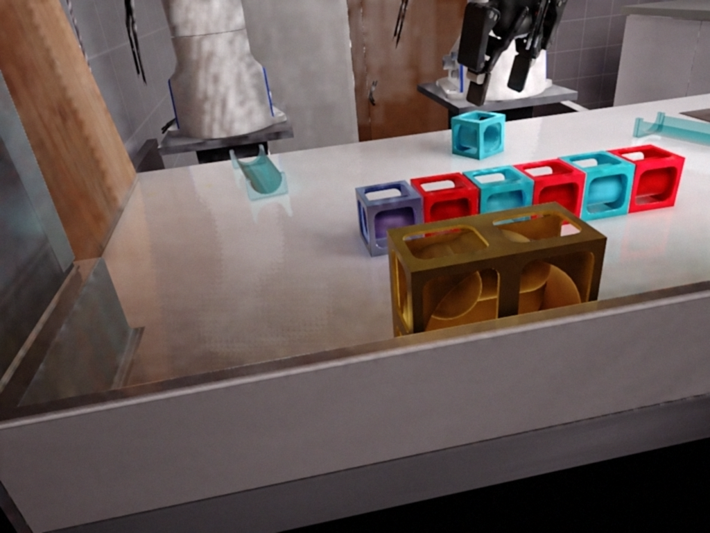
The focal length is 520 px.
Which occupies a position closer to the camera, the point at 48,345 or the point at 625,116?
the point at 48,345

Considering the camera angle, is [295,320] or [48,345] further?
[295,320]

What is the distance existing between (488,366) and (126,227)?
1.405 ft

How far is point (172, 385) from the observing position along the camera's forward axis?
8.24 inches

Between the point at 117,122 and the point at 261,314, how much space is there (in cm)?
71.1

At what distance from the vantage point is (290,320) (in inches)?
13.87

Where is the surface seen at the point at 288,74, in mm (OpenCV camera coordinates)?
(-246, -704, 1892)

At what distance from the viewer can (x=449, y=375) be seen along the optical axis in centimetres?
22.5

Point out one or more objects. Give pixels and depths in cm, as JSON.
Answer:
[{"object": "red hollow block", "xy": [558, 182], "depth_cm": 41.9}, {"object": "purple cube", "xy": [381, 214], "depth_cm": 41.6}, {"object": "turquoise cube", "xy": [608, 172], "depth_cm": 42.6}, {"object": "translucent teal holder", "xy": [683, 125], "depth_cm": 61.0}, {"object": "red cube", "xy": [654, 171], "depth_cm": 44.3}]

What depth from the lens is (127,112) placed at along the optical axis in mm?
980

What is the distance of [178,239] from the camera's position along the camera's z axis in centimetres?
49.0

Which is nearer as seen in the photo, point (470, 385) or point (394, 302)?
point (470, 385)

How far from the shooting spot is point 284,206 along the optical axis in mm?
539

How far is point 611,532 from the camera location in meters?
0.309

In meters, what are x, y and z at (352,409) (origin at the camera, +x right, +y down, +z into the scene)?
(-0.001, 0.062, 0.224)

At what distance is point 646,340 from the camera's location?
23.7 cm

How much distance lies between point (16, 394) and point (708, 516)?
0.389 meters

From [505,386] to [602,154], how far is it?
311 mm
